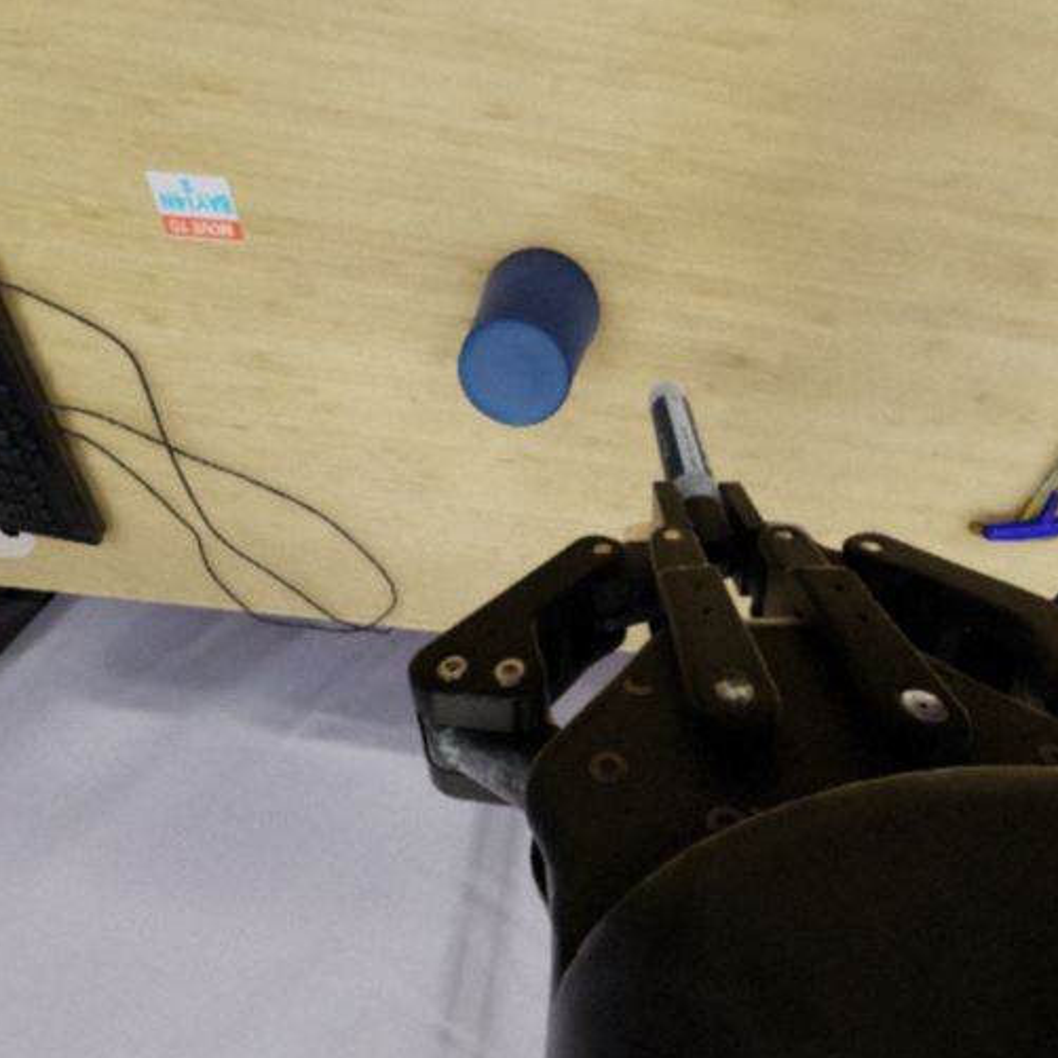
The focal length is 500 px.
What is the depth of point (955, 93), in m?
0.286
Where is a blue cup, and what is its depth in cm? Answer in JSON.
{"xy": [533, 341], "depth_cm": 25.2}
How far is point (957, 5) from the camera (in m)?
0.265
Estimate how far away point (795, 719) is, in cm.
7.5
